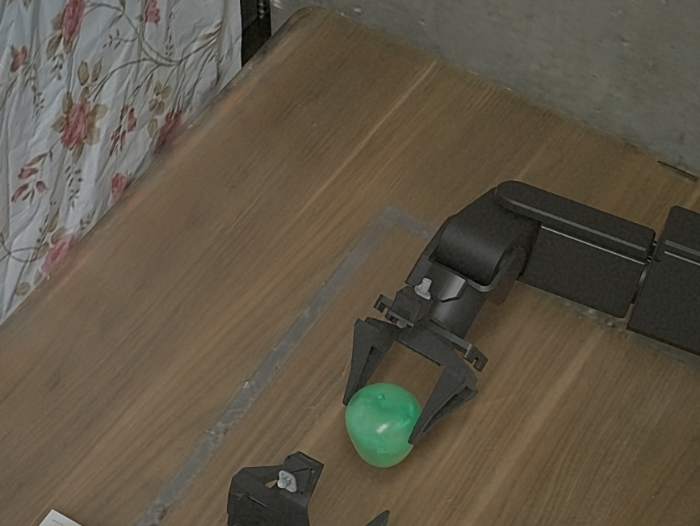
What's the distance between point <312, 374> and point <676, 477>?
[1] 0.37 m
[2] 0.21 m
=> 1
How far off is point <316, 401> from whoever took this picture?
[1] 3.55 m
[2] 1.67 m
[3] 7.54 m
[4] 16.00 m
=> 2
Find the distance between point <64, 127> and the camera.
[1] 1.69 m
[2] 3.49 m
=> 1
need distance point <316, 401> to point <64, 127>
[1] 0.19 m
[2] 0.37 m
[3] 0.73 m
[4] 1.43 m
=> 2
please estimate depth for point <676, 477>
[1] 2.38 m
[2] 5.15 m
[3] 3.50 m
[4] 1.62 m
=> 4
Give me the range from the camera to point <593, 455>.
[1] 1.63 m
[2] 3.00 m
[3] 5.50 m
[4] 0.89 m
=> 1
What's the distance to point <312, 374> from the camera position?
[1] 1.15 m
[2] 1.69 m
=> 2
Camera distance of point <173, 439>?
[1] 1.65 m
[2] 0.83 m
=> 1
